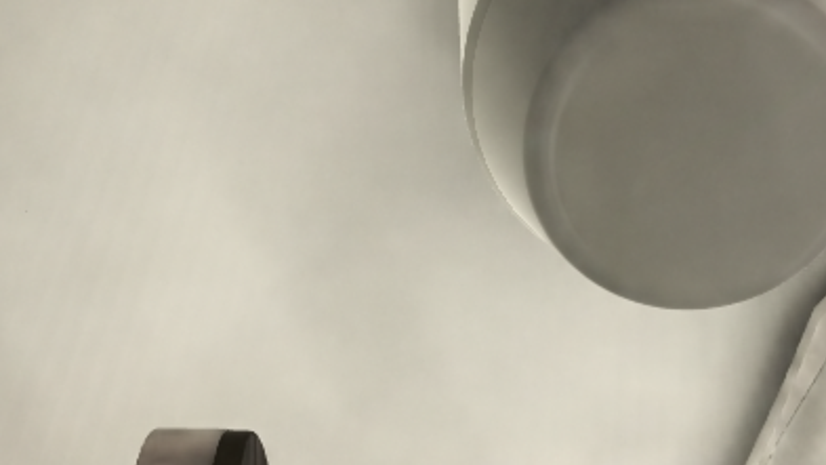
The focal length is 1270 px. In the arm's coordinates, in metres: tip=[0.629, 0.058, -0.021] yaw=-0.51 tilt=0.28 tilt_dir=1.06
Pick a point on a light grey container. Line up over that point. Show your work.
Light grey container: pixel (629, 95)
Going straight down, the gripper lands at: (629, 287)
Gap right in the image ≈ -0.001 m
Gap up in the image ≈ 0.021 m
Image right, in the arm's axes = (cos(yaw), sin(yaw)) = (cos(-0.51), sin(-0.51)) = (0.873, -0.488)
Image up, in the arm's axes = (-sin(yaw), cos(yaw)) = (0.488, 0.873)
Move = gap right × image right + gap up × image up = -0.001 × (0.873, -0.488) + 0.021 × (0.488, 0.873) = (0.009, 0.019) m
New position = tip + move = (0.629, 0.058) + (0.009, 0.019) = (0.638, 0.077) m
Distance to move = √(0.009² + 0.019²) = 0.021 m
Lined up before moving (within 0.02 m)? 0.021 ≥ 0.02, so no
